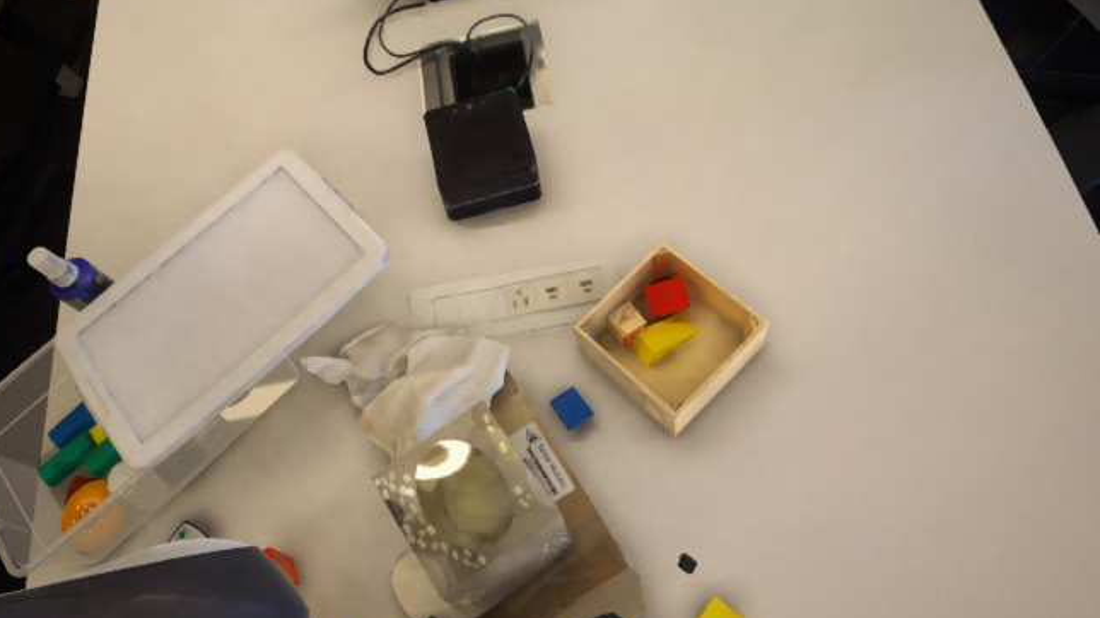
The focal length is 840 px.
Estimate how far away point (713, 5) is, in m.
1.065
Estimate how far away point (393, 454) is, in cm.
80.7
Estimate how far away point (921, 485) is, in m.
0.753
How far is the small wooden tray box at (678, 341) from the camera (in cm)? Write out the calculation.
Real size ≈ 13.9 cm
Edge pixels: (618, 283), (724, 384)
Size in pixels = √((724 − 618)² + (384 − 283)²) = 146 px
Distance from the camera = focal length × real size ÷ size in pixels = 840 × 13.9 ÷ 146 = 80.0 cm
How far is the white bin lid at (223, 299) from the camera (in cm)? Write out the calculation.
Real size ≈ 33.6 cm
Edge pixels: (90, 412), (344, 198)
Size in pixels = √((344 − 90)² + (412 − 198)²) = 332 px
Distance from the camera = focal length × real size ÷ size in pixels = 840 × 33.6 ÷ 332 = 85.0 cm
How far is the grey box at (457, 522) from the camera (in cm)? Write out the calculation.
Real size ≈ 10.8 cm
Edge pixels: (415, 553), (530, 472)
Size in pixels = √((530 − 415)² + (553 − 472)²) = 141 px
Distance from the camera = focal length × real size ÷ size in pixels = 840 × 10.8 ÷ 141 = 64.3 cm
